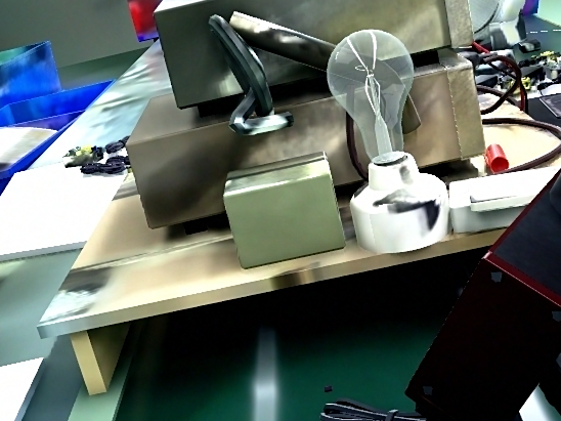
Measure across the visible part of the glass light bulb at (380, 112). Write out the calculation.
Actual size ≈ 18.0 cm
Edge pixels: (364, 29), (408, 250)
Size in the image = √((408 - 364)² + (250 - 29)²) = 225 px
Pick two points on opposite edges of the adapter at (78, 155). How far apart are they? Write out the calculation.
Actual size ≈ 7.5 cm
Edge pixels: (62, 159), (102, 151)
Size in the image = √((102 - 62)² + (159 - 151)²) = 41 px
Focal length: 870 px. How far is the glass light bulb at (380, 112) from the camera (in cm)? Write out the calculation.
Depth = focal length · actual size / size in the image = 870 · 18.0 / 225 = 69.6 cm
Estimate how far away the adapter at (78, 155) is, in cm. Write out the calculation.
Depth = focal length · actual size / size in the image = 870 · 7.5 / 41 = 159.1 cm
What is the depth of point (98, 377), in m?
0.767
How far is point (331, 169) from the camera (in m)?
0.828
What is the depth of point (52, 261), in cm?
115.0
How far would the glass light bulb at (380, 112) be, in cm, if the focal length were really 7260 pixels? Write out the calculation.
Depth = focal length · actual size / size in the image = 7260 · 18.0 / 225 = 580.8 cm
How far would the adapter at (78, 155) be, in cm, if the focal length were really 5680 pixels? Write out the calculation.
Depth = focal length · actual size / size in the image = 5680 · 7.5 / 41 = 1039.0 cm
